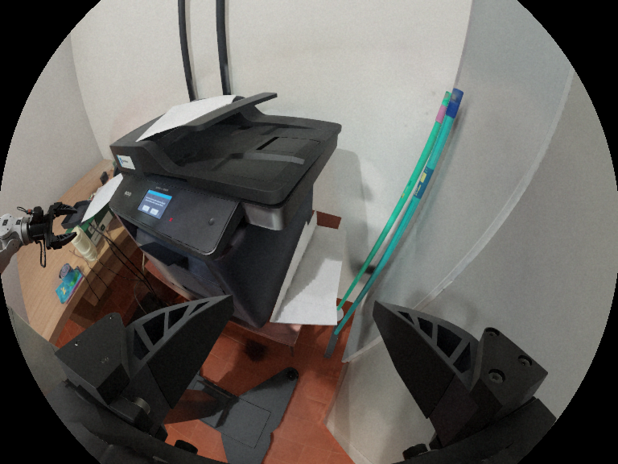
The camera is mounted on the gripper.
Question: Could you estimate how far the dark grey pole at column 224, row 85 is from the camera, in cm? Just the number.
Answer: 58.0

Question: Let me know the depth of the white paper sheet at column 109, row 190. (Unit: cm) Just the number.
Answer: 65.7

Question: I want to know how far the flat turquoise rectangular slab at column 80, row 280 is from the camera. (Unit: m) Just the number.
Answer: 0.513

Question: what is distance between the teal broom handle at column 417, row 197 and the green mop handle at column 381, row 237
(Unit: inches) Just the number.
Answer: 9.2

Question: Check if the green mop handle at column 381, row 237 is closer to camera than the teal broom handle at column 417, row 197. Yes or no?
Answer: No

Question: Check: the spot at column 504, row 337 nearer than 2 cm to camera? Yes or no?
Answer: No

